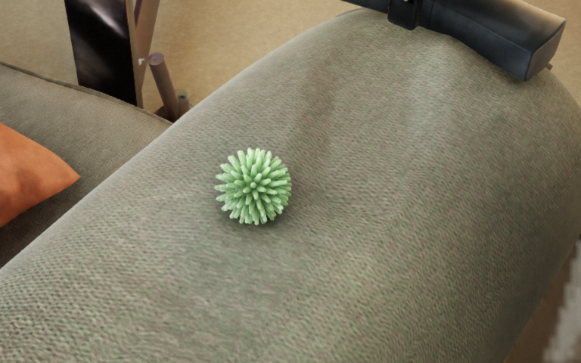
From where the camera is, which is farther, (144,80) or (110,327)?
(144,80)

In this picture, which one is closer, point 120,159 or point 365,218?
point 365,218

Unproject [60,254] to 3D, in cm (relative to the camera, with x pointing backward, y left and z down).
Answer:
(-41.6, 12.0, 3.8)

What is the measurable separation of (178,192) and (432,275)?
14.7 centimetres

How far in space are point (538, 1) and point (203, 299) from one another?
5.533ft

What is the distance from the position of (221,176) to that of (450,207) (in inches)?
5.43

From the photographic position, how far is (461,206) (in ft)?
1.526

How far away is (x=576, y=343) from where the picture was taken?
1.987ft

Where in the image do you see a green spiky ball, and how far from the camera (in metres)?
[253,181], 0.410 metres

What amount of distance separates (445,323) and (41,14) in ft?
4.982

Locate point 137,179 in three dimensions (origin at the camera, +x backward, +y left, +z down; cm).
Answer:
(-46.2, 8.9, -0.1)

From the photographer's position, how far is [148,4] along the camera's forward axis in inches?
63.77

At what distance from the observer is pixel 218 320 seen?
0.380m

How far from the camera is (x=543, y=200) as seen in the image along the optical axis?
20.25 inches

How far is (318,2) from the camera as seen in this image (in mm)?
1832

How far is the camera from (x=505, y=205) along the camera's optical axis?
1.596 feet

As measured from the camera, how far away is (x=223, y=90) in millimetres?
545

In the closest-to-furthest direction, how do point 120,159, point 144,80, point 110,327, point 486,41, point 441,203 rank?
point 110,327
point 441,203
point 486,41
point 120,159
point 144,80
